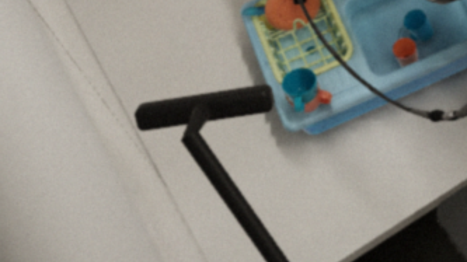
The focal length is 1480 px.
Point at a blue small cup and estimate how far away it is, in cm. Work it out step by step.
Pixel: (425, 31)
Opposite edges: (408, 13), (431, 36)
Apparent size = √((431 - 408)² + (36 - 13)²) = 33 px
Actual size ≈ 5.8 cm
Depth = focal length × actual size / apparent size = 1480 × 5.8 / 33 = 260.1 cm
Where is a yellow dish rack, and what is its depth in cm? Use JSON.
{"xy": [258, 24], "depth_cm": 255.8}
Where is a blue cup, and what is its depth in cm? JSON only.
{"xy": [298, 91], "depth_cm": 244.7}
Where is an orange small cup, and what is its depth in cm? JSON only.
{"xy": [404, 48], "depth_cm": 252.0}
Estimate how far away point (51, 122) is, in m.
1.445
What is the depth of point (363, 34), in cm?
258.0
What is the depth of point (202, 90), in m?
2.634
